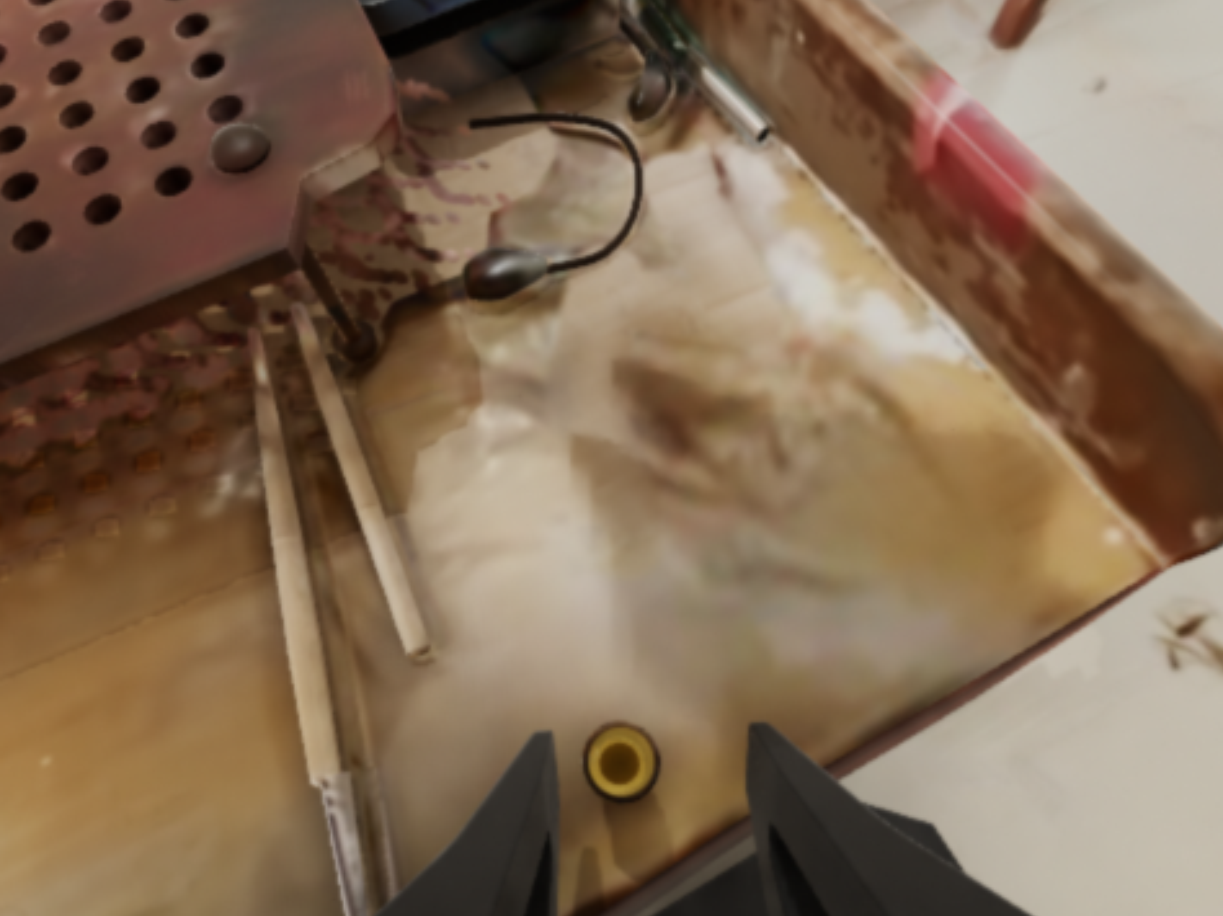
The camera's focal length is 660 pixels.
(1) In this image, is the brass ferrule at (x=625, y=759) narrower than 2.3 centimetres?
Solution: Yes
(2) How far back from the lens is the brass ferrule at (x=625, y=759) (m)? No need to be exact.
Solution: 0.14 metres
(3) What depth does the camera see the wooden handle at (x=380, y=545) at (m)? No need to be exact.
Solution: 0.16 metres
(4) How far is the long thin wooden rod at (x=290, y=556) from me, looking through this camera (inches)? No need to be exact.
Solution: 6 inches
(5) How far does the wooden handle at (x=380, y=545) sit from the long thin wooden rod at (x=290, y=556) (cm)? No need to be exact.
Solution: 2 centimetres
